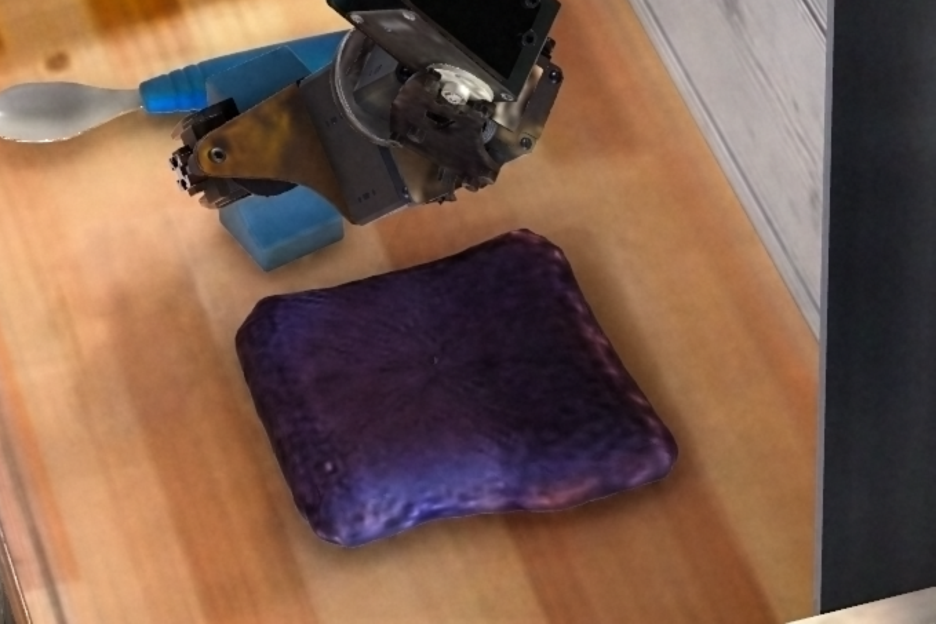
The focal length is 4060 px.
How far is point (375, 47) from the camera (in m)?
1.155
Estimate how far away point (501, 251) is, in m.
1.241
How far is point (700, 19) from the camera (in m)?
1.280
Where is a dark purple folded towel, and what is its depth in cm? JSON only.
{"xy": [520, 357], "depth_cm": 120.4}
